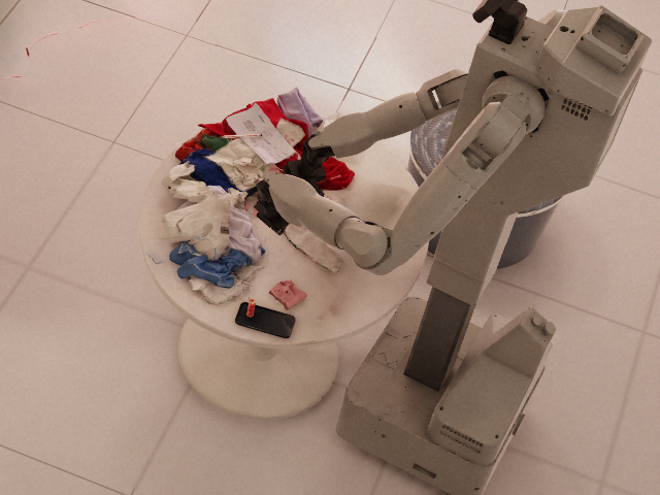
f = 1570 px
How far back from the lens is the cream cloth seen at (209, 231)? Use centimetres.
438

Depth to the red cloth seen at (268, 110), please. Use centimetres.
480

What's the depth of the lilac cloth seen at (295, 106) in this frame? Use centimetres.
482

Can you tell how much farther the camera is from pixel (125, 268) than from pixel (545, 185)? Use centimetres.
120

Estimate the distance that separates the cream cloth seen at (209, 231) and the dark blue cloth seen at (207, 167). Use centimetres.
27

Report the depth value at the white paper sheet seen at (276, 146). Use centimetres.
471

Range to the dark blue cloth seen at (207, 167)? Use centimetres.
457

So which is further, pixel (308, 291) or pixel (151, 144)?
pixel (151, 144)

